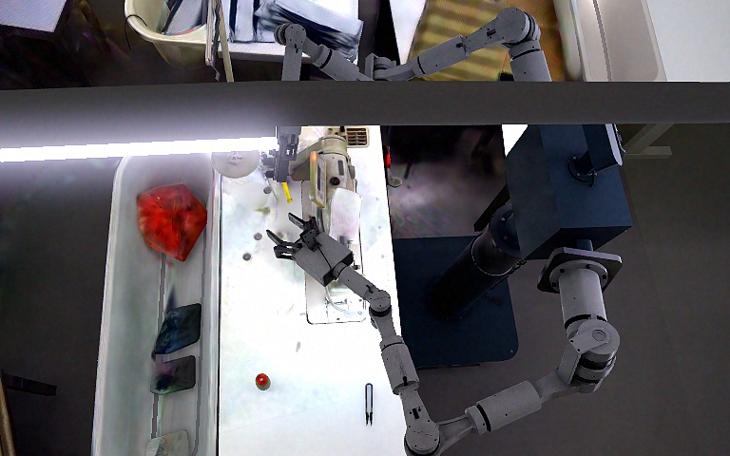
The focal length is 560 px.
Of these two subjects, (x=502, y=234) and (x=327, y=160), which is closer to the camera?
(x=502, y=234)

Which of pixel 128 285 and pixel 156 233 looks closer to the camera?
pixel 128 285

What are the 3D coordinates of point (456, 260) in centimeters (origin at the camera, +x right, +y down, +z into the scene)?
(31.2, 11.2, 189.5)

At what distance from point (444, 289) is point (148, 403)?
1.07 meters

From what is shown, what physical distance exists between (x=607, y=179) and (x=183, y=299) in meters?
1.41

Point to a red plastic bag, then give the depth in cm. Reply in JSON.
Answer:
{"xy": [177, 233], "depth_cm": 189.6}

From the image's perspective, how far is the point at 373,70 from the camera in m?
1.47

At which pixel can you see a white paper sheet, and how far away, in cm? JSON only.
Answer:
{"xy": [340, 211], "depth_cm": 156.3}

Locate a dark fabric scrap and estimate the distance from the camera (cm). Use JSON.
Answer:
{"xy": [180, 380], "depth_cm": 179.9}

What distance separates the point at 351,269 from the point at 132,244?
3.037ft

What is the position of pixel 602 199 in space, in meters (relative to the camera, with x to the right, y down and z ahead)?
(0.501, -0.059, 1.177)

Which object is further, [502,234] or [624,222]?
[502,234]

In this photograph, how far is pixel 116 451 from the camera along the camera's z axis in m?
1.59

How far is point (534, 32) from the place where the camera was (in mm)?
1325

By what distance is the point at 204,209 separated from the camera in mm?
1984

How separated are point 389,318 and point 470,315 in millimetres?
1126

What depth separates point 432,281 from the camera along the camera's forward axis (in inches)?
89.26

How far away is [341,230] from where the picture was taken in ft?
5.08

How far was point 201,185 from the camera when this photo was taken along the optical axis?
2.01 m

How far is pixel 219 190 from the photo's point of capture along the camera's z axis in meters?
1.79
